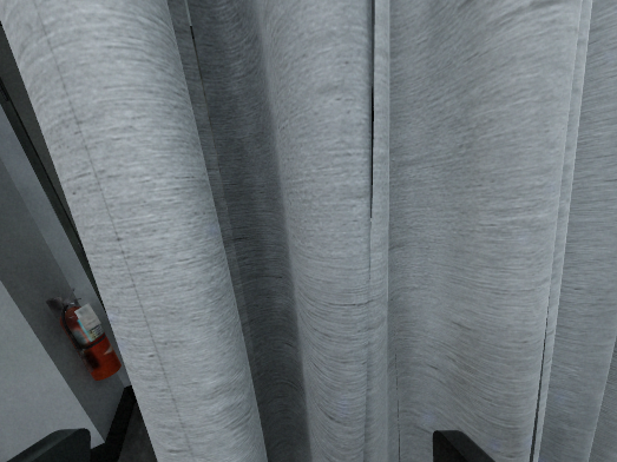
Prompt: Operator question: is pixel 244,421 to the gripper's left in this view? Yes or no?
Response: yes

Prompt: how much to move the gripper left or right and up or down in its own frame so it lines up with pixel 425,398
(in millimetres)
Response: 151mm right, then 91mm down

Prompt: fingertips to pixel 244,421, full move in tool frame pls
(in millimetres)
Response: 33mm left, then 68mm down, then 113mm forward

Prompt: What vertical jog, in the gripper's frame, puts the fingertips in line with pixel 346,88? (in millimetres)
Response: 139mm up

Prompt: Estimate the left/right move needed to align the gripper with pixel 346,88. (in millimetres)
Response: 33mm right

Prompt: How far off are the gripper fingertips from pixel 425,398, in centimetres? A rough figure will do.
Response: 26cm

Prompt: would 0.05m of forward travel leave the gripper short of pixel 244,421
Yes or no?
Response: yes

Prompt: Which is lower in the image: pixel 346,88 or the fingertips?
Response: the fingertips

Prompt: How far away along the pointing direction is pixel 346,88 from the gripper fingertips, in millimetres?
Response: 34mm

